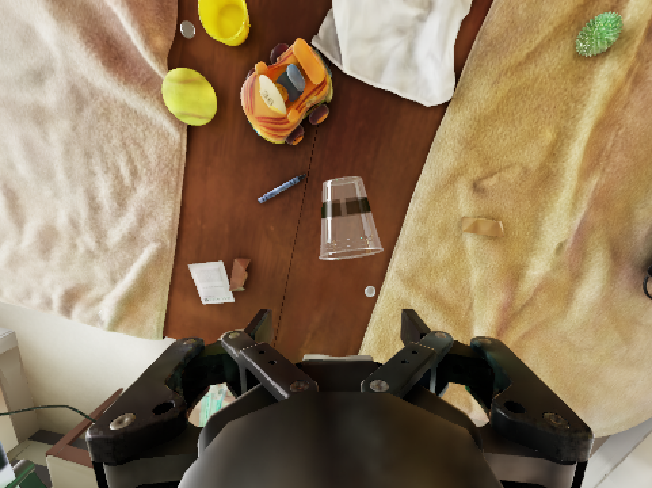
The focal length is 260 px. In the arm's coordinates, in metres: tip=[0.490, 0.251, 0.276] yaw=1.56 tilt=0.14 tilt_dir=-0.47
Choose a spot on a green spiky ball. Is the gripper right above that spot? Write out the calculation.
Green spiky ball: at (588, 37)
Going straight down, the gripper lands at: (344, 248)
Offset right in the image ≈ 0.281 m
Offset up in the image ≈ 0.242 m
Image right, in the arm's axes = (cos(yaw), sin(yaw)) = (cos(1.56), sin(1.56)) = (0.011, 1.000)
Image up, in the arm's axes = (-sin(yaw), cos(yaw)) = (-1.000, 0.011)
Move = offset right * image right + offset up * image up = 0.281 * (0.011, 1.000) + 0.242 * (-1.000, 0.011) = (-0.239, 0.284) m
Target = tip + move = (0.490, 0.251) + (-0.239, 0.284) = (0.251, 0.535) m
Distance to move = sqrt((-0.239)^2 + 0.284^2) = 0.371 m
Lined up (within 0.02 m)? 0.371 >= 0.02, so no
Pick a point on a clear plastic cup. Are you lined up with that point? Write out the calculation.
Clear plastic cup: at (343, 229)
Going straight down, the gripper lands at: (344, 248)
Offset right in the image ≈ -0.001 m
Offset up in the image ≈ 0.024 m
Image right, in the arm's axes = (cos(yaw), sin(yaw)) = (cos(1.56), sin(1.56)) = (0.011, 1.000)
Image up, in the arm's axes = (-sin(yaw), cos(yaw)) = (-1.000, 0.011)
Move = offset right * image right + offset up * image up = -0.001 * (0.011, 1.000) + 0.024 * (-1.000, 0.011) = (-0.024, -0.001) m
Target = tip + move = (0.490, 0.251) + (-0.024, -0.001) = (0.466, 0.250) m
Distance to move = sqrt((-0.024)^2 + (-0.001)^2) = 0.024 m
Lined up (within 0.02 m)? 0.024 >= 0.02, so no
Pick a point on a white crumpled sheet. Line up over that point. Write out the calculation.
White crumpled sheet: at (380, 25)
Going straight down, the gripper lands at: (344, 248)
Offset right in the image ≈ 0.041 m
Offset up in the image ≈ 0.269 m
Image right, in the arm's axes = (cos(yaw), sin(yaw)) = (cos(1.56), sin(1.56)) = (0.011, 1.000)
Image up, in the arm's axes = (-sin(yaw), cos(yaw)) = (-1.000, 0.011)
Move = offset right * image right + offset up * image up = 0.041 * (0.011, 1.000) + 0.269 * (-1.000, 0.011) = (-0.269, 0.044) m
Target = tip + move = (0.490, 0.251) + (-0.269, 0.044) = (0.221, 0.295) m
Distance to move = sqrt((-0.269)^2 + 0.044^2) = 0.273 m
Lined up before moving (within 0.02 m)? 0.273 >= 0.02, so no
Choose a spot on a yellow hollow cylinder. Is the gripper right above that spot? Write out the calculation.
Yellow hollow cylinder: at (227, 2)
Going straight down, the gripper lands at: (344, 248)
Offset right in the image ≈ -0.155 m
Offset up in the image ≈ 0.302 m
Image right, in the arm's axes = (cos(yaw), sin(yaw)) = (cos(1.56), sin(1.56)) = (0.011, 1.000)
Image up, in the arm's axes = (-sin(yaw), cos(yaw)) = (-1.000, 0.011)
Move = offset right * image right + offset up * image up = -0.155 * (0.011, 1.000) + 0.302 * (-1.000, 0.011) = (-0.304, -0.152) m
Target = tip + move = (0.490, 0.251) + (-0.304, -0.152) = (0.186, 0.099) m
Distance to move = sqrt((-0.304)^2 + (-0.152)^2) = 0.340 m
Lined up (within 0.02 m)? 0.340 >= 0.02, so no
